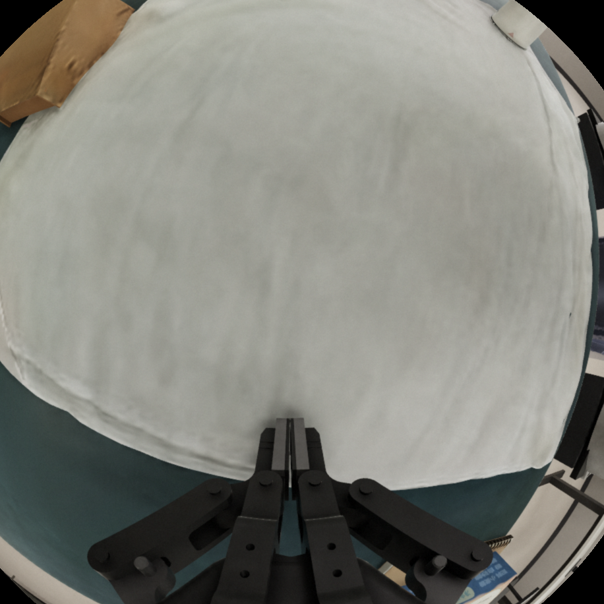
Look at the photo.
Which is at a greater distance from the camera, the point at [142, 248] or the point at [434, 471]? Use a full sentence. For the point at [142, 248] versus the point at [434, 471], the deeper object is the point at [434, 471].
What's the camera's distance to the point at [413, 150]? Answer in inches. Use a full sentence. Measured from the camera, the point at [413, 150] is 5.3 inches away.
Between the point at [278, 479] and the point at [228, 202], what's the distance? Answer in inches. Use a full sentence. From the point at [278, 479] to the point at [228, 202] it is 4.9 inches.
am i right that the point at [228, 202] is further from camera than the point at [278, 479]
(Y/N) Y.
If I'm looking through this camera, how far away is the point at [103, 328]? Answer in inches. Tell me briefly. The depth of the point at [103, 328] is 4.5 inches.
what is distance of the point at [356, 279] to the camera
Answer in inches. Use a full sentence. Relative to the camera, the point at [356, 279] sits at a depth of 5.2 inches.
